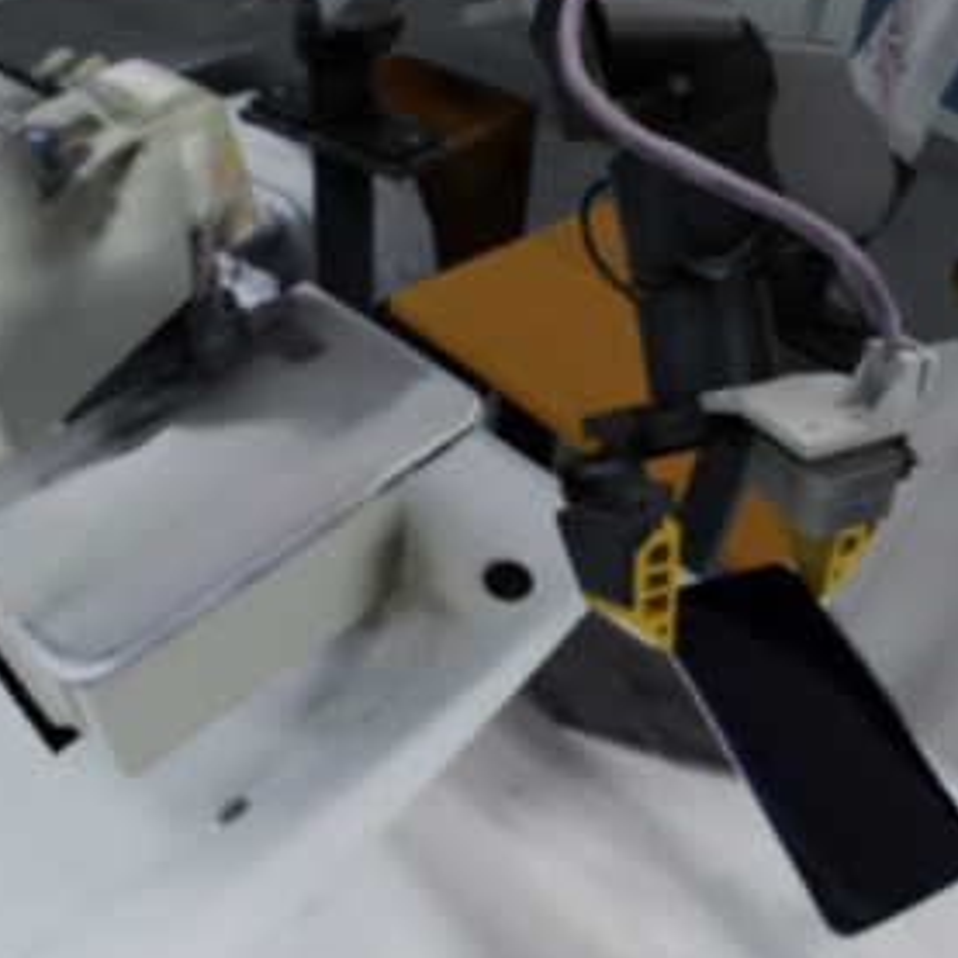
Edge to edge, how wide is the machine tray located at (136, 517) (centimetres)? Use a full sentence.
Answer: The width of the machine tray located at (136, 517) is 14.9cm.
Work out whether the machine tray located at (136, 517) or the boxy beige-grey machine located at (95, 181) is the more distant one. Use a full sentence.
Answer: From the camera's viewpoint, the farther of the machine tray located at (136, 517) and the boxy beige-grey machine located at (95, 181) is the machine tray.
